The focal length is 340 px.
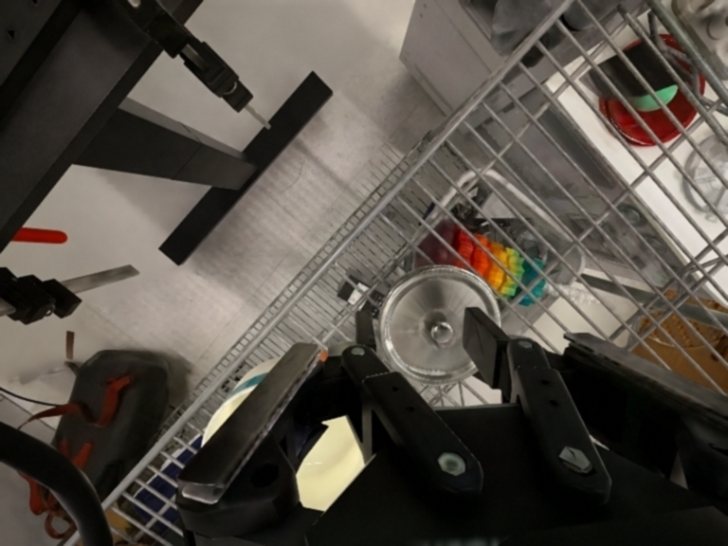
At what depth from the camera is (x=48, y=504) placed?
842 millimetres

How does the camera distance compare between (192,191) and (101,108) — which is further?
(192,191)

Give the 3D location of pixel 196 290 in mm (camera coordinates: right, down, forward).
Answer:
(-504, 53, 1028)

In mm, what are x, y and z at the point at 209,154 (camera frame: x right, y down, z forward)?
(-270, -207, 598)

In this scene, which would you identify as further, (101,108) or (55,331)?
(55,331)

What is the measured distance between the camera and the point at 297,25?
0.905 metres

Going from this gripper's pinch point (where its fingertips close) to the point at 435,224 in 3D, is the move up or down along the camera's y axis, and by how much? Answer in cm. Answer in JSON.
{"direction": "up", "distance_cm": 6.8}

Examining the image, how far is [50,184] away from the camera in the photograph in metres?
0.247

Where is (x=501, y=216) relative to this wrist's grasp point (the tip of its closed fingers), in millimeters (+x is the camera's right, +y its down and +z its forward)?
(280, -151, 585)

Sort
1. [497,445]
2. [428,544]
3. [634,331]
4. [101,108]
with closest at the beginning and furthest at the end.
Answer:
[428,544], [497,445], [101,108], [634,331]

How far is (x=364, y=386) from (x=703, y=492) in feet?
0.268

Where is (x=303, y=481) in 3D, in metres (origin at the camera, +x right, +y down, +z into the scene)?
(-0.055, 0.189, 0.310)

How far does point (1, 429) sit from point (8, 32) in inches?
10.99

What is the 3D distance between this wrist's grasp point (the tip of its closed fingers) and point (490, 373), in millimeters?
44

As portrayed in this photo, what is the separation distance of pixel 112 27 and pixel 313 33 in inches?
33.02

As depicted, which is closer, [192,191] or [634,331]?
[634,331]

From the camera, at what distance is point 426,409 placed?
86 millimetres

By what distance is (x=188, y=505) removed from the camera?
2.65 inches

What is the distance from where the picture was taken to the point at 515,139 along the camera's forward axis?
0.914 feet

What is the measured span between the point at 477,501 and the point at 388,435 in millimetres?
38

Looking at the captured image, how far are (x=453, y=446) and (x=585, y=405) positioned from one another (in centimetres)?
7.4

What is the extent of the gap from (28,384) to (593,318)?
1.791 meters

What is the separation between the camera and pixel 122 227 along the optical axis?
38.82 inches

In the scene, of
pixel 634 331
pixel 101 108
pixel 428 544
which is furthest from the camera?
pixel 634 331

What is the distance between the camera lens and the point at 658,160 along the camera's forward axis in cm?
28.9

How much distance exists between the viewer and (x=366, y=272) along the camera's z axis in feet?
3.395

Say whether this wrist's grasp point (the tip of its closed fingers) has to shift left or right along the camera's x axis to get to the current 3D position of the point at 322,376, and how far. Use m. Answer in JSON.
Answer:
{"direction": "left", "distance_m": 0.041}
